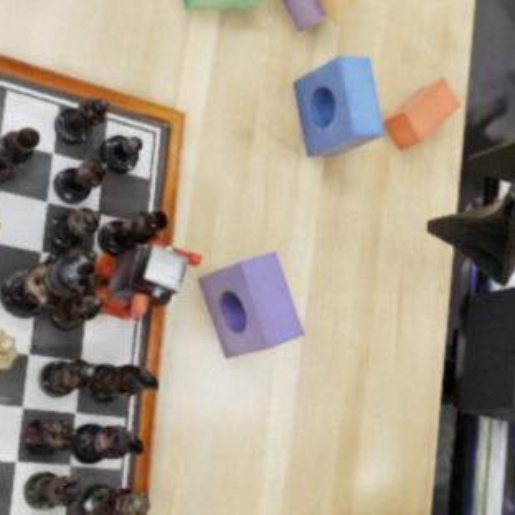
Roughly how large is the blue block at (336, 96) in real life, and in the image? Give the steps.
Actual span ~ 8.5 cm
Edge pixels: (329, 61), (347, 151)
Apparent span = sqrt((347 - 329)**2 + (151 - 61)**2) = 92 px
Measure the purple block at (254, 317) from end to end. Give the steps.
Actual span ~ 7.5 cm
Edge pixels: (236, 263), (266, 349)
Apparent span = sqrt((266 - 236)**2 + (349 - 263)**2) = 91 px
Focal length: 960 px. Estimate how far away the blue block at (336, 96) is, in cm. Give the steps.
Distance = focal length * actual span / apparent span = 960 * 8.5 / 92 = 88.7 cm
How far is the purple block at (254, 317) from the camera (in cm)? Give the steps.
Distance = focal length * actual span / apparent span = 960 * 7.5 / 91 = 79.1 cm
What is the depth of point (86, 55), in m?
0.792
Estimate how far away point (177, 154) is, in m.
0.812
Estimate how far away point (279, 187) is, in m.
0.895
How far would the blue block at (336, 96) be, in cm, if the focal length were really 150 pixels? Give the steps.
Distance = focal length * actual span / apparent span = 150 * 8.5 / 92 = 13.9 cm
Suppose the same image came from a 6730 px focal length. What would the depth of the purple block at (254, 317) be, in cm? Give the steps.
Distance = focal length * actual span / apparent span = 6730 * 7.5 / 91 = 554.7 cm
